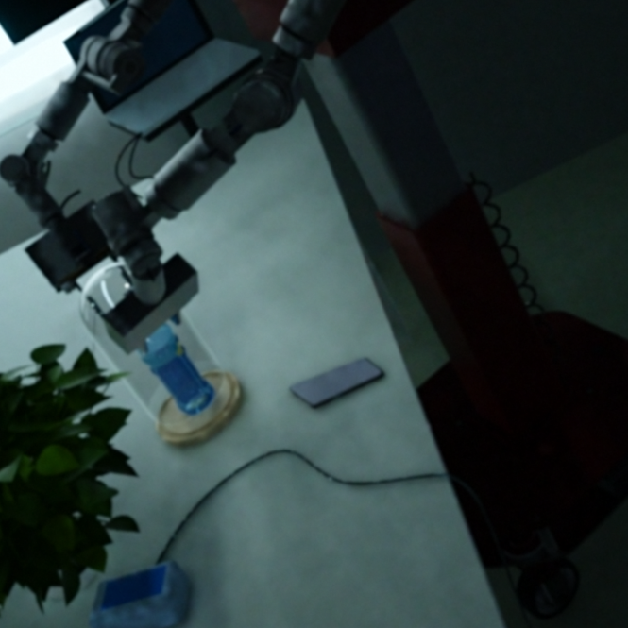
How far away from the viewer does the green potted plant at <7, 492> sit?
1.45 m.

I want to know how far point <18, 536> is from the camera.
1.50 m.

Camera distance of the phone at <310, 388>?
1.76 m.

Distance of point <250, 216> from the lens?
2.31 m.

